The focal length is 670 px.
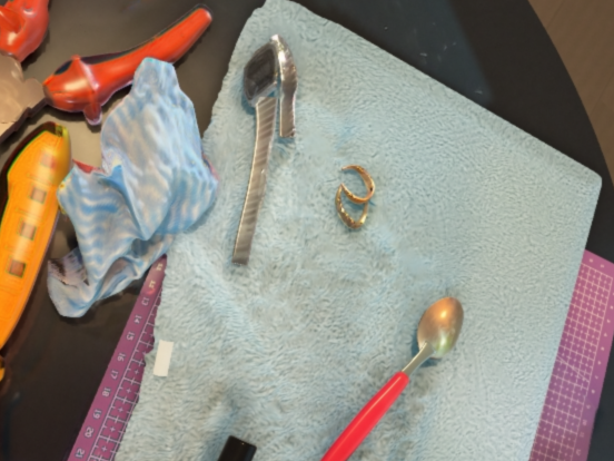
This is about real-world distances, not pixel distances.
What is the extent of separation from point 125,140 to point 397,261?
0.169 metres

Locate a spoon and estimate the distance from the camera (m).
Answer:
(444, 335), 0.391 m

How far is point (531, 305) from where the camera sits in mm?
424

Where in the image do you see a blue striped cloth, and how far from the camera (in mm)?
(139, 157), 334 mm

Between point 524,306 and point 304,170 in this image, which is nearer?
point 304,170

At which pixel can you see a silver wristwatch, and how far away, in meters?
(276,56), 0.391 meters

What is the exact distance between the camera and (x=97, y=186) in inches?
12.92

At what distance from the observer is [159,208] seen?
1.059 feet

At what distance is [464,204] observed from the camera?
0.422 meters

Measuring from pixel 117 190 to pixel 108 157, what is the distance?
1.7 cm

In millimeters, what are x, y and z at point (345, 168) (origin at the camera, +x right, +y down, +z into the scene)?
(23, -37, 396)

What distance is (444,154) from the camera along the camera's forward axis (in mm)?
424

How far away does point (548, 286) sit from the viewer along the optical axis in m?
0.431

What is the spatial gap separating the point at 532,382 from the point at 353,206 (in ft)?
0.526

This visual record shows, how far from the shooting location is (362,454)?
0.370 metres

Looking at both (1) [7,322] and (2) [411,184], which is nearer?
(1) [7,322]

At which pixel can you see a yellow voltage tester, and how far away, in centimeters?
[11,218], 33.0 centimeters

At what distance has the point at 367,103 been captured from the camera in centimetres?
41.3

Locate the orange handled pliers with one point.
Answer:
[11, 31]

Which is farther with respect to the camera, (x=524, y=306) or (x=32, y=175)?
(x=524, y=306)

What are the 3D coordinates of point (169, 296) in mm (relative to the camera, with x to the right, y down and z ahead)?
(-72, 35, 353)

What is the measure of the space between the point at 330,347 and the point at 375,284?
1.82 inches
